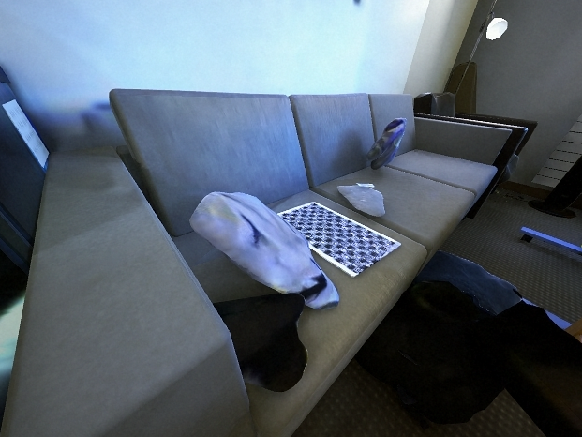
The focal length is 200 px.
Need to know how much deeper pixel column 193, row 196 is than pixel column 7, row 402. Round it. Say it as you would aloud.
forty-five centimetres

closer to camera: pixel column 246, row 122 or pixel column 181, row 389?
pixel column 181, row 389

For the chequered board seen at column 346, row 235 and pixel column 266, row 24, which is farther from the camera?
pixel column 266, row 24

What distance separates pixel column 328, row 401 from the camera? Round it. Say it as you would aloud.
sixty-four centimetres

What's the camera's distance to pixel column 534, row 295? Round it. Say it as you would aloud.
one hundred centimetres

